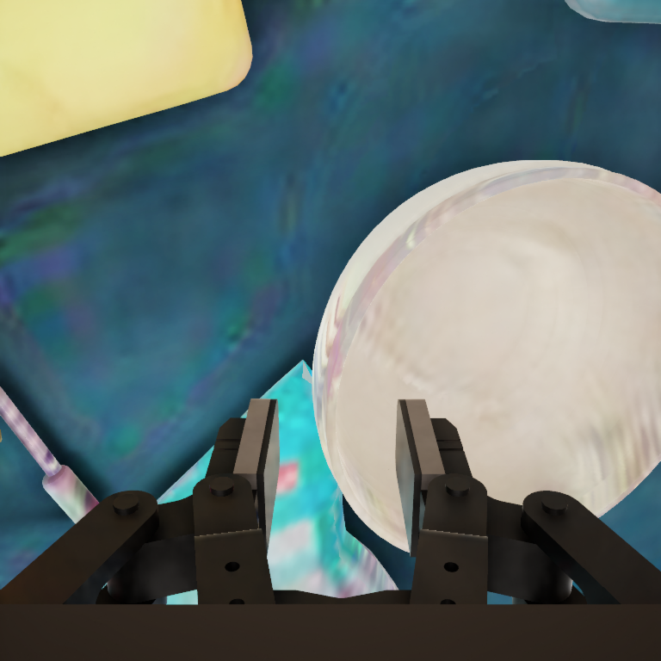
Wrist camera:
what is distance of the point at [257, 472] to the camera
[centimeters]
16.9 centimeters
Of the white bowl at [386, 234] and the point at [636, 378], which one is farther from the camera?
The point at [636, 378]
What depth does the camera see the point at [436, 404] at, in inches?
10.9 inches
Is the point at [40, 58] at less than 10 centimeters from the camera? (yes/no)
No
